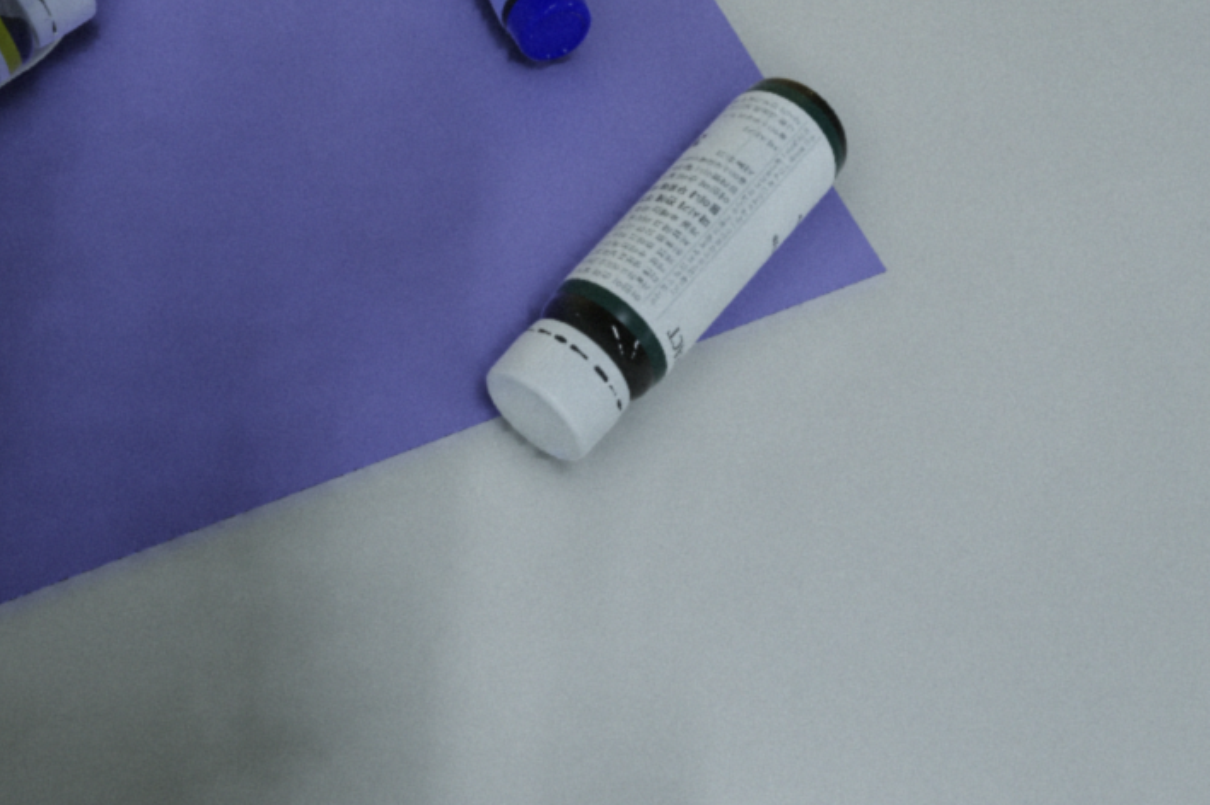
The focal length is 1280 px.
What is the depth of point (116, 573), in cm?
21.3
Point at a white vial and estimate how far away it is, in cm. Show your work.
Location: (760, 157)
Edges: (654, 184), (754, 274)
Size in the image = √((754 − 654)² + (274 − 184)²) = 135 px
True size ≈ 2.3 cm
Depth = focal length × true size ÷ size in the image = 1280 × 2.3 ÷ 135 = 21.8 cm
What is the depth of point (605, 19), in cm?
25.8
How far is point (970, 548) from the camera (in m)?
0.224
